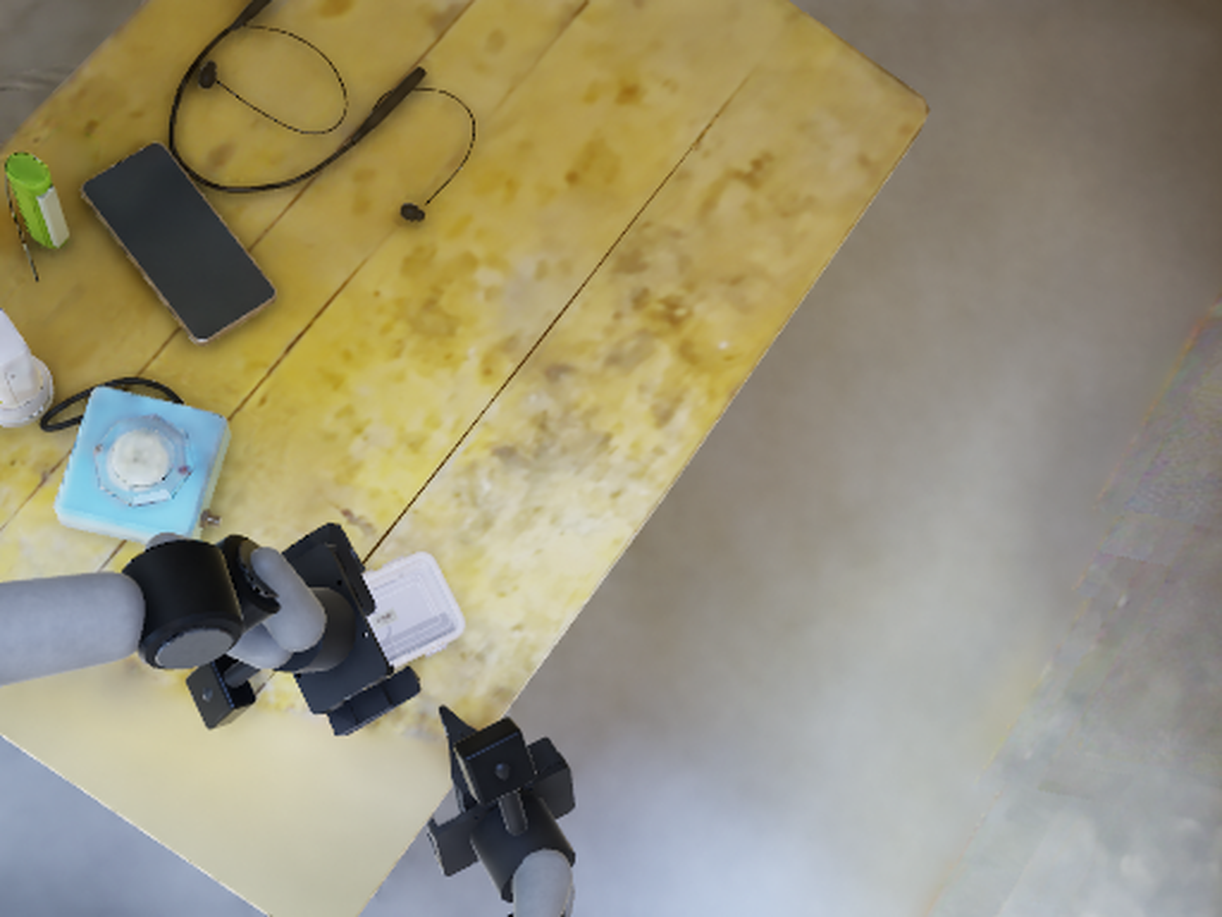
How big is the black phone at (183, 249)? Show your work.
True span ≈ 16.8 cm
Edges: (117, 162), (241, 324)
Span in the image = √((241 − 117)² + (324 − 162)²) = 204 px
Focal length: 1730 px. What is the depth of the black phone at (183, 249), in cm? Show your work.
Distance = focal length × true span ÷ span in the image = 1730 × 16.8 ÷ 204 = 142.5 cm
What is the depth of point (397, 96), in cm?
142.9
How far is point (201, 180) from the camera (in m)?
1.384
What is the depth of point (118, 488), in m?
1.259
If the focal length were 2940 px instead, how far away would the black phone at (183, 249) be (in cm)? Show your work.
Distance = focal length × true span ÷ span in the image = 2940 × 16.8 ÷ 204 = 242.1 cm
